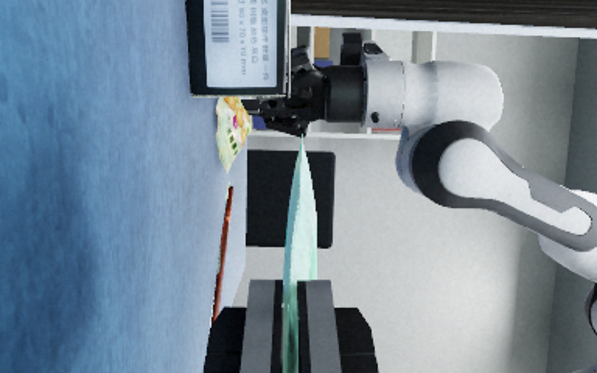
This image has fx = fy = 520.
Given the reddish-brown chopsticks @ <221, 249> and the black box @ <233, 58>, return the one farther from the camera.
I think the reddish-brown chopsticks.
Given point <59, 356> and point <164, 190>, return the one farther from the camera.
I think point <164, 190>.
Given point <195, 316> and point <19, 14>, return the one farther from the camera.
I think point <195, 316>.
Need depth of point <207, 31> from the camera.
Roughly 0.419 m.
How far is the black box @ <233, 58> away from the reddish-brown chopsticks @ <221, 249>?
That's roughly 0.296 m.
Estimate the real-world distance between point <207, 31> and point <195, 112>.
Best guess: 0.079 m.
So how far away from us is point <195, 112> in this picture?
Close to 0.469 m.
